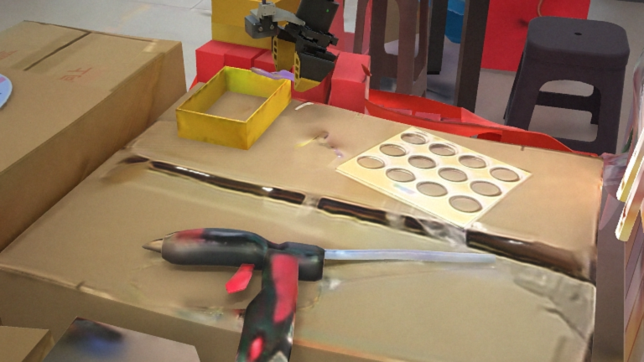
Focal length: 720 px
**Answer this for the image: the cream insert tray located at [424, 200] closer to the camera than the black red glue gun located at [277, 330]?**
No

**Of the surface at [474, 120] and the surface at [80, 80], which has the smaller depth?**
The surface at [80, 80], it seems.

**What's the camera depth reading for the surface at [420, 184]?**
Somewhere near 101.8 centimetres.

